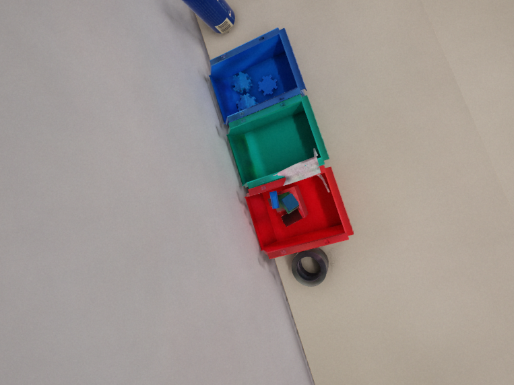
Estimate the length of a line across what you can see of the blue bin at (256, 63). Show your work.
Actual size ≈ 12.4 cm
Edges: (242, 44), (266, 107)
Size in pixels = sqrt((266 - 242)^2 + (107 - 44)^2) = 67 px
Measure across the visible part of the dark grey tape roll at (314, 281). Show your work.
Actual size ≈ 6.2 cm
Edges: (291, 267), (327, 267)
Size in pixels = 327 - 291 = 36 px
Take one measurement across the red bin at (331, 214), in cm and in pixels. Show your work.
Actual size ≈ 13.6 cm
Edges: (283, 170), (309, 249)
Size in pixels = sqrt((309 - 283)^2 + (249 - 170)^2) = 83 px
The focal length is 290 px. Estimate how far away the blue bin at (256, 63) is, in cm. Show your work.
Depth = focal length * actual size / size in pixels = 290 * 12.4 / 67 = 53.7 cm
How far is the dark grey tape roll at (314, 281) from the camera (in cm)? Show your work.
Depth = focal length * actual size / size in pixels = 290 * 6.2 / 36 = 49.9 cm
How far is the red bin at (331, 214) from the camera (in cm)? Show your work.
Depth = focal length * actual size / size in pixels = 290 * 13.6 / 83 = 47.5 cm
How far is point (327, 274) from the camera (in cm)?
52.9
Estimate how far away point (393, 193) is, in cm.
50.0
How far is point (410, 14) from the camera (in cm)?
49.8
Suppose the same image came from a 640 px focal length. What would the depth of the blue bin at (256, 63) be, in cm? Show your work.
Depth = focal length * actual size / size in pixels = 640 * 12.4 / 67 = 118.4 cm
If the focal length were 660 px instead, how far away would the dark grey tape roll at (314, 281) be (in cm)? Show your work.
Depth = focal length * actual size / size in pixels = 660 * 6.2 / 36 = 113.7 cm
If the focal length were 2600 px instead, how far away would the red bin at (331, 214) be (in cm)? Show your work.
Depth = focal length * actual size / size in pixels = 2600 * 13.6 / 83 = 426.0 cm
